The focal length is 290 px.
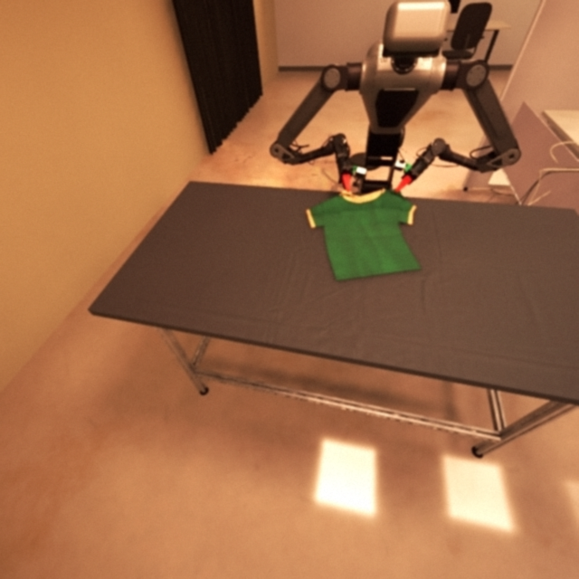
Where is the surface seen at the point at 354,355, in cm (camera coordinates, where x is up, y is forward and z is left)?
(-19.0, 83.4, -18.5)

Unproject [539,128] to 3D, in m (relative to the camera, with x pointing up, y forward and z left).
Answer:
(1.143, 2.062, -1.770)

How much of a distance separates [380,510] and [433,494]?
0.871ft

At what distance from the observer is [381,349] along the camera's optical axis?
0.84 metres

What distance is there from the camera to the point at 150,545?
1.29 metres

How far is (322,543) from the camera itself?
4.146 feet

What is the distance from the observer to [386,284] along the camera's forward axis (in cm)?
100.7

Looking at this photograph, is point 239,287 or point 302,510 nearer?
point 239,287

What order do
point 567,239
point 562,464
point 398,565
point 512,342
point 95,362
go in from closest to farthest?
point 512,342, point 567,239, point 398,565, point 562,464, point 95,362

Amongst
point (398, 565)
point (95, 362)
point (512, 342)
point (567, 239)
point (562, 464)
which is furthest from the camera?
point (95, 362)

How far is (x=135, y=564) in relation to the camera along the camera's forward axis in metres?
1.25

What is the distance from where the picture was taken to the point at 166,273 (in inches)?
43.07

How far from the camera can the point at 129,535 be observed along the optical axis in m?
1.31

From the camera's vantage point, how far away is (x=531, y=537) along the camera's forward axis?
1243 mm

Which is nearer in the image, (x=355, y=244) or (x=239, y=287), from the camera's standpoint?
(x=239, y=287)

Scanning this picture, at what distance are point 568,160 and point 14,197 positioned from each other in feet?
10.85

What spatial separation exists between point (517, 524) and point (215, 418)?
1485 millimetres

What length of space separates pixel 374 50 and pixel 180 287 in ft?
3.63

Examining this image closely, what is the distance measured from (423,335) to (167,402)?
1.49m

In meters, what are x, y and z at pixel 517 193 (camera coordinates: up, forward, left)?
(0.730, 2.207, -1.723)

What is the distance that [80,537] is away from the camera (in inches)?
51.77

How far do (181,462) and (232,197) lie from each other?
136.7cm

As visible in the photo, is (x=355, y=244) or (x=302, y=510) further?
(x=302, y=510)
